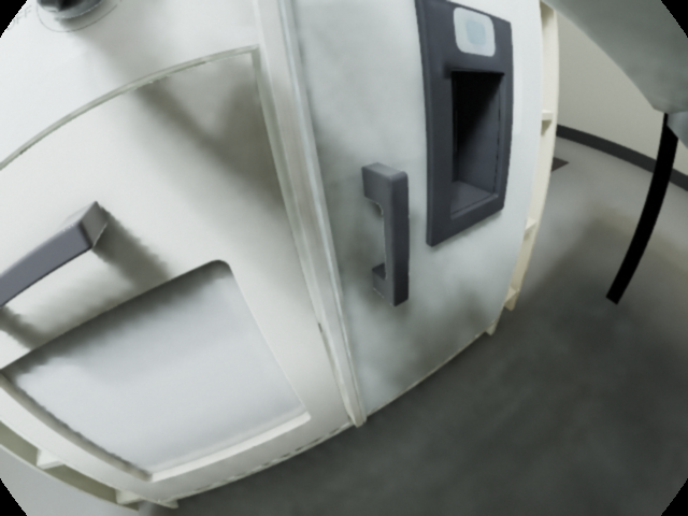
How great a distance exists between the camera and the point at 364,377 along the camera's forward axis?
0.268 meters

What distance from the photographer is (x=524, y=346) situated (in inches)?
15.98

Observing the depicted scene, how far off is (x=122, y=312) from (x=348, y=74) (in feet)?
0.596

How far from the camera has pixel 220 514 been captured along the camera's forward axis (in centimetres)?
24.5

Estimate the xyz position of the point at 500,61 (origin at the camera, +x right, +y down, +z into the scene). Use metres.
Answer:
(0.121, -0.152, 0.157)

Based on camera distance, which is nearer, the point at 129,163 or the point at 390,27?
the point at 129,163

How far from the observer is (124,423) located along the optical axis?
156 millimetres

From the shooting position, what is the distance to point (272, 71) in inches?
3.95

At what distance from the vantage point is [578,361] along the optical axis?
0.348m

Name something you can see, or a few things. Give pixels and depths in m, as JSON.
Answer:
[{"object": "oven door", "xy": [149, 338], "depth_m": 0.143}]

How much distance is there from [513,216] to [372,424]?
1.088 ft

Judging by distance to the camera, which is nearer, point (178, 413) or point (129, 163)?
point (129, 163)

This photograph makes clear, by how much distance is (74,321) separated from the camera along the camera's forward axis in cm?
10.2

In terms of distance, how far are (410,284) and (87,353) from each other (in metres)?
0.249

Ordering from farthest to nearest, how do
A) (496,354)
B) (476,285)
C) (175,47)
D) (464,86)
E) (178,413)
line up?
(496,354) > (476,285) > (464,86) > (178,413) > (175,47)

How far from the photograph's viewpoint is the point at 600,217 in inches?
26.81

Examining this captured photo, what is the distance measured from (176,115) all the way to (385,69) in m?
0.109

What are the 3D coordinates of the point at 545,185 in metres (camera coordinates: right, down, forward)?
(0.290, -0.104, 0.324)
